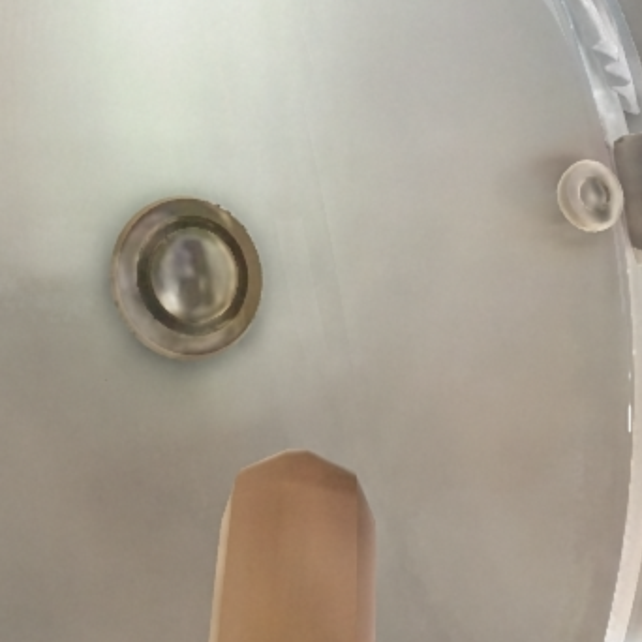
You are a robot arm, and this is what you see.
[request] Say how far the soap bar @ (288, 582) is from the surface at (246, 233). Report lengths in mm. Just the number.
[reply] 148
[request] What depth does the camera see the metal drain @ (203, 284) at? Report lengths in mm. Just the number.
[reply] 168
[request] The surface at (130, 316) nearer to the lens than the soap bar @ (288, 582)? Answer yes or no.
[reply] no
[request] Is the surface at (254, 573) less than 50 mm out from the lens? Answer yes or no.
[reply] no
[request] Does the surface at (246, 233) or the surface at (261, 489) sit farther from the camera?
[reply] surface at (246, 233)
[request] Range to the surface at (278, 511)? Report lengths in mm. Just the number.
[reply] 69
